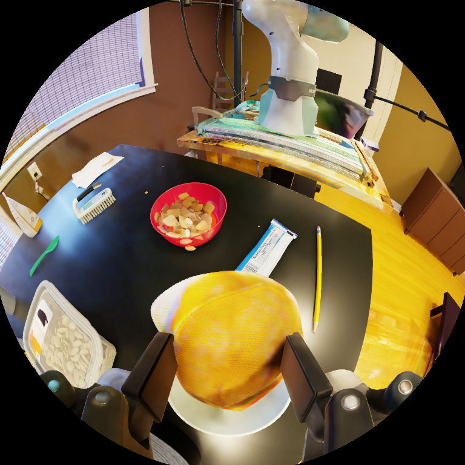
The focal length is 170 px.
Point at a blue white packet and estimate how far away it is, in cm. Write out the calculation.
Pixel: (263, 258)
Endpoints: (255, 244), (278, 261)
Apparent size = sqrt((278 - 255)**2 + (261 - 244)**2) = 29 px
Physical size ~ 4.2 cm
Distance from the camera = focal length * physical size / apparent size = 170 * 4.2 / 29 = 24.6 cm
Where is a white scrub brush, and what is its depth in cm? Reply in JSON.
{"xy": [97, 201], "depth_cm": 28.0}
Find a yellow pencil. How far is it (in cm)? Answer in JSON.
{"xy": [318, 277], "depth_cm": 21.8}
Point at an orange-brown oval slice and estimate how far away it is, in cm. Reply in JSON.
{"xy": [230, 344], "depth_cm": 5.7}
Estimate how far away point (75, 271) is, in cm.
21.1
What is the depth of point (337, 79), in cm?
51.6
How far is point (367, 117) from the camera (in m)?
0.358
